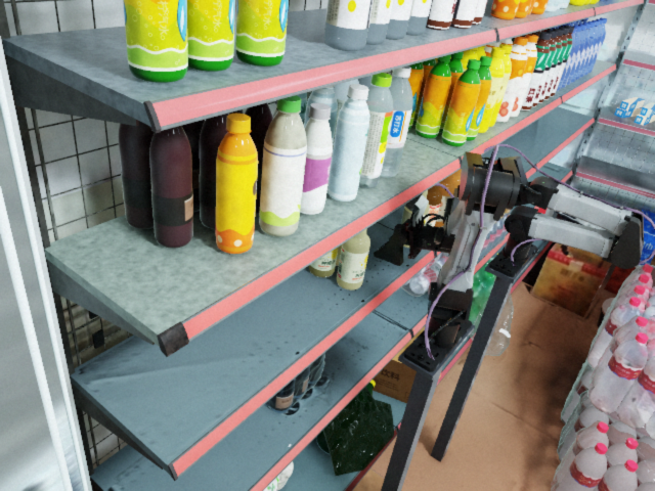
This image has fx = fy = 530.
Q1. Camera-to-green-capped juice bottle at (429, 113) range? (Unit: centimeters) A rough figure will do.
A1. The green-capped juice bottle at (429, 113) sits about 136 cm away.

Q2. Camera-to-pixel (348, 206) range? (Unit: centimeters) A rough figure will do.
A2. Pixel (348, 206) sits about 103 cm away.

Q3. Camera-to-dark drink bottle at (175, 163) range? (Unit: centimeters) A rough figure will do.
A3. The dark drink bottle at (175, 163) sits about 76 cm away.

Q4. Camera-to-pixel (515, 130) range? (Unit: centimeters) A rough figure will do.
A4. Pixel (515, 130) sits about 160 cm away.

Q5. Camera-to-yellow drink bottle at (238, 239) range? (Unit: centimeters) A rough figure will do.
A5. The yellow drink bottle at (238, 239) sits about 83 cm away.

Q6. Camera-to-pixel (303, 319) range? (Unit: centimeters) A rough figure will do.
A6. Pixel (303, 319) sits about 115 cm away.

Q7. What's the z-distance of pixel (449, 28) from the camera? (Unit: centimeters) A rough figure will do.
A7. I'd estimate 109 cm.

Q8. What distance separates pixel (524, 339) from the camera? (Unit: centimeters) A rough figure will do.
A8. Around 258 cm.

